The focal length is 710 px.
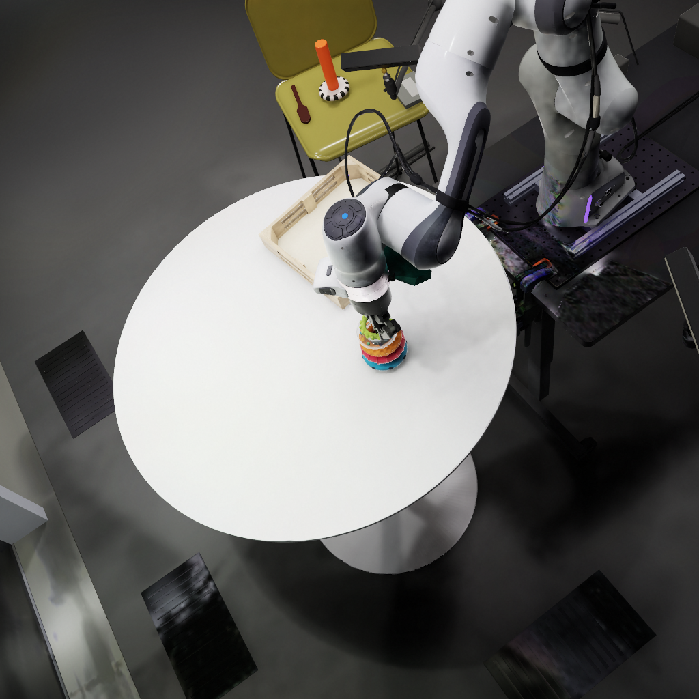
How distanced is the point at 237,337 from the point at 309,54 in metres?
1.30

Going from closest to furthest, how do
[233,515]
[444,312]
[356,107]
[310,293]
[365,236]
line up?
[365,236]
[233,515]
[444,312]
[310,293]
[356,107]

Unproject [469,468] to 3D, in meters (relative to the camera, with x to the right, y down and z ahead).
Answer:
(0.408, 0.406, 2.431)

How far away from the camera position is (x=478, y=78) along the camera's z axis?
1052mm

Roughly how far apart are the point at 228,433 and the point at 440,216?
0.69m

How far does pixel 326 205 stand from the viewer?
1.74 metres

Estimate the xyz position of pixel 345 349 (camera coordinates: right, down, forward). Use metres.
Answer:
(-0.008, 0.001, 1.536)

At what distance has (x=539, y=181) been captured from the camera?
1.69 meters

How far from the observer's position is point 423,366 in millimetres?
1474

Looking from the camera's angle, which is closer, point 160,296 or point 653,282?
point 653,282

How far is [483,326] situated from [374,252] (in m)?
0.44

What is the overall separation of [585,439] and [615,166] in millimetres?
1044

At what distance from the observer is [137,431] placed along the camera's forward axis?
1.56 metres

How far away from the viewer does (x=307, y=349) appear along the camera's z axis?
5.113 feet

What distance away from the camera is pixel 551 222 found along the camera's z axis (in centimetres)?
162.9

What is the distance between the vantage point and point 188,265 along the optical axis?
175.6 cm

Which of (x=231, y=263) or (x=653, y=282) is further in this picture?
(x=231, y=263)
